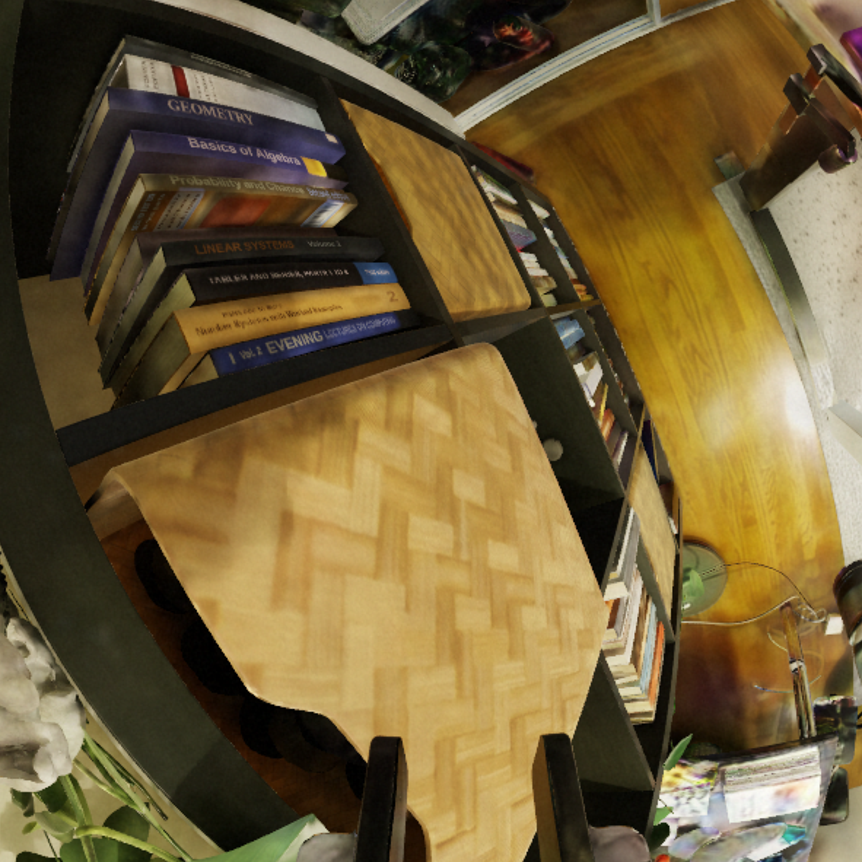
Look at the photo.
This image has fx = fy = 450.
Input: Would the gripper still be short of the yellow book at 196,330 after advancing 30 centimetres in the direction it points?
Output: no
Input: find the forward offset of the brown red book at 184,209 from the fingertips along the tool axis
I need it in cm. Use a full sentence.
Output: Along the gripper's pointing direction, the brown red book at 184,209 lies ahead of the fingertips by 22.8 centimetres.
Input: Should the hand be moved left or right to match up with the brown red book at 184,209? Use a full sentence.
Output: In this image, the brown red book at 184,209 sits on the gripper's left.
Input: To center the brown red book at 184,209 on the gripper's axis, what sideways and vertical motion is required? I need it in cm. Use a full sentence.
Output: The alignment correction needed for the brown red book at 184,209 in the end effector's frame is 19.6 centimetres to the left and 17.8 centimetres up.
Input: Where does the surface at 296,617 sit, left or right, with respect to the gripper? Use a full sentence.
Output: With the gripper as reference, the surface at 296,617 sits to the left.
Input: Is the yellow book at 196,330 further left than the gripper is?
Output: yes
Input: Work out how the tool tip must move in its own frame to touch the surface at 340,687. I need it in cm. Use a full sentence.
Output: Measured from the fingertips in the tool frame, the surface at 340,687 lies 4.8 centimetres to the left, 3.6 centimetres down and 5.1 centimetres forward.
